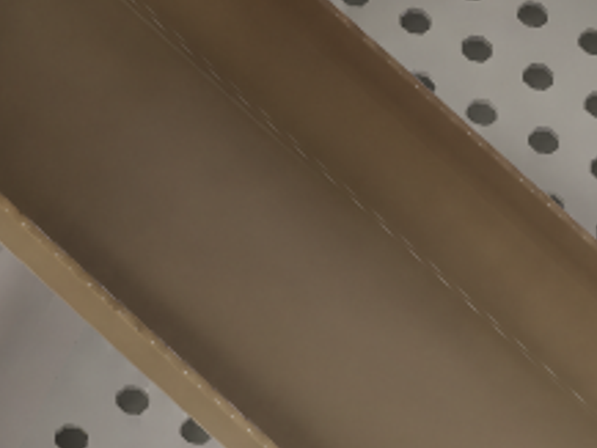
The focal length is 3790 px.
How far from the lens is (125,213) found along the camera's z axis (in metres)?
0.443

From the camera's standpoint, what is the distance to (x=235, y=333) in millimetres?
439

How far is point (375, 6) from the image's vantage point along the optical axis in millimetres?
590

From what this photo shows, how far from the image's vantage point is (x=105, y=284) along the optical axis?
0.438 meters

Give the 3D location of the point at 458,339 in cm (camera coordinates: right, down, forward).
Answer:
(1.9, 1.4, 44.7)

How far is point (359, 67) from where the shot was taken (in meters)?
0.449

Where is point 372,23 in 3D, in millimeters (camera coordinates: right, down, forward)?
(12, -31, 589)

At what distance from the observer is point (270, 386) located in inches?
17.21

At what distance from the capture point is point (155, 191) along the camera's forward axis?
446 millimetres

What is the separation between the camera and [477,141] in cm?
44.2

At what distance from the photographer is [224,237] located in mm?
445
